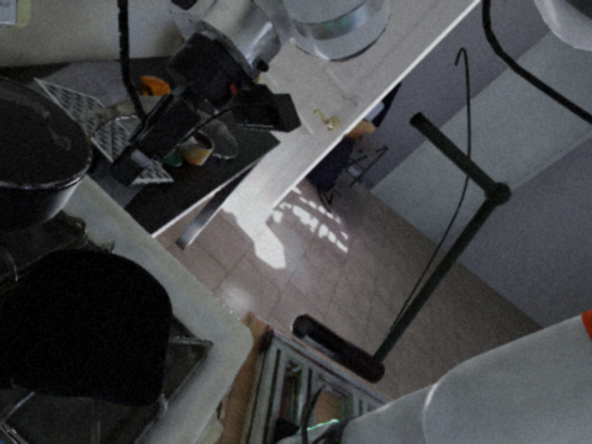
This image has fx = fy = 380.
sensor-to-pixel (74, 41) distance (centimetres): 94.1
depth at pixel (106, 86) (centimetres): 100.6
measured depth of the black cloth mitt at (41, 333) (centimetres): 32.7
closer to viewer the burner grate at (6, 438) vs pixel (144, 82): burner grate at (6, 438)
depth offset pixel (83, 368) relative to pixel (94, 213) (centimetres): -20.6
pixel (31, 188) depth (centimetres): 34.7
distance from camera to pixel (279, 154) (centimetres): 232.8
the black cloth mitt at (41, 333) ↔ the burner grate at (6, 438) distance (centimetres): 9.3
